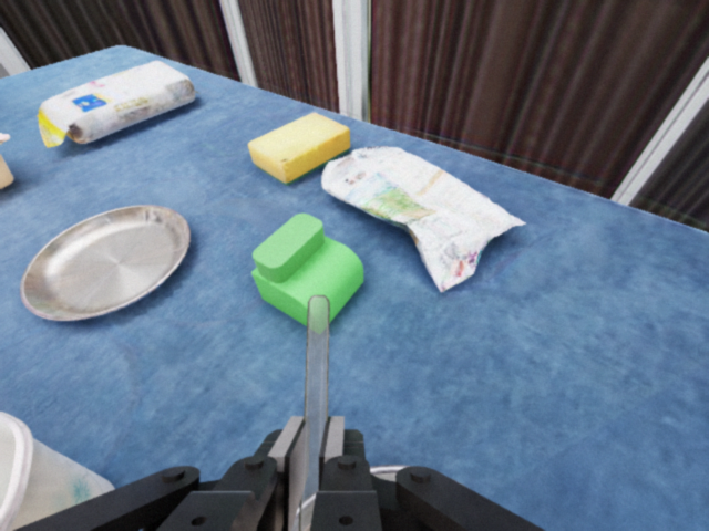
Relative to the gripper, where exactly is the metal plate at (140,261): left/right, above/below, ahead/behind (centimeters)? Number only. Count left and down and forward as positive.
(18.7, -9.3, 17.7)
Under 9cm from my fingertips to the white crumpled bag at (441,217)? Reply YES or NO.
NO
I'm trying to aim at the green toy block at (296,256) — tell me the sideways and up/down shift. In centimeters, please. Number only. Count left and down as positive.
(2.8, -8.8)
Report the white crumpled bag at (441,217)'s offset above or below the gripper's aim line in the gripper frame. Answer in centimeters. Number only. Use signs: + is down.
-13.0
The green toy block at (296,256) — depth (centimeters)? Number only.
24.0
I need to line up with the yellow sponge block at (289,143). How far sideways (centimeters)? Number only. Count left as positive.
6.1
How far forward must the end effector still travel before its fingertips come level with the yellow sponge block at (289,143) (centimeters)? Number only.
23.4
